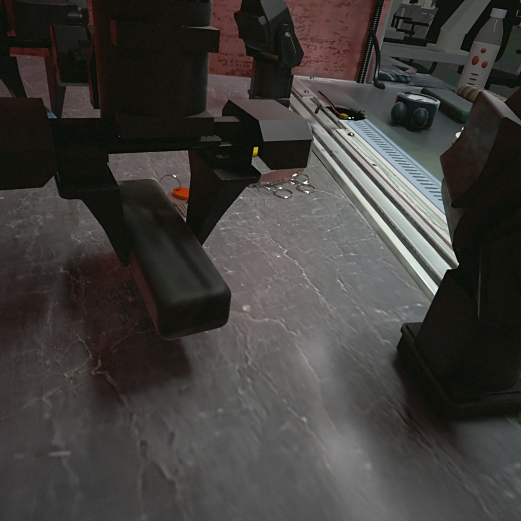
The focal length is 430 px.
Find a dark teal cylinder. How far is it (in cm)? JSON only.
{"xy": [426, 109], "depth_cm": 73.9}
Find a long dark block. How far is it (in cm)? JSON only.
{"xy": [161, 274], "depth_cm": 23.5}
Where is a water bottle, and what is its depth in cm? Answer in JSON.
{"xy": [484, 59], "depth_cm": 100.1}
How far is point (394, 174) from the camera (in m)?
0.565
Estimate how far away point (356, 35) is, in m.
1.021
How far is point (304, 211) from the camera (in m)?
0.450
